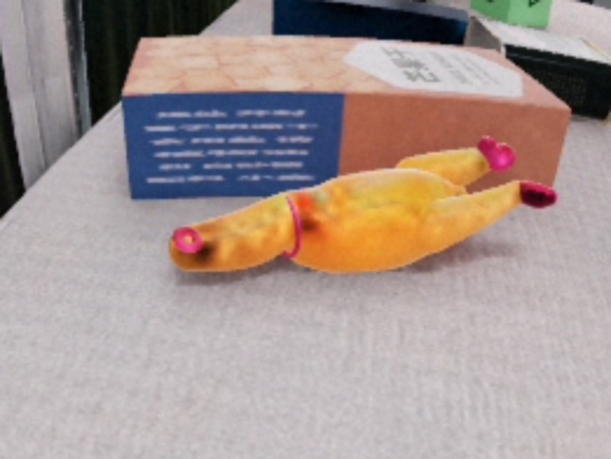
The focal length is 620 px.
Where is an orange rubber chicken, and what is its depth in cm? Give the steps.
Location: (410, 214)
Opposite edges: (349, 175), (375, 271)
Span in the image = √((375 − 349)² + (271 − 175)²) = 99 px
Real span ≈ 3.6 cm
Distance from the camera = focal length × real span ÷ span in the image = 620 × 3.6 ÷ 99 = 22.5 cm
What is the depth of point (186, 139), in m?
0.253
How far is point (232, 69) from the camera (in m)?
0.263
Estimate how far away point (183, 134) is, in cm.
25.1
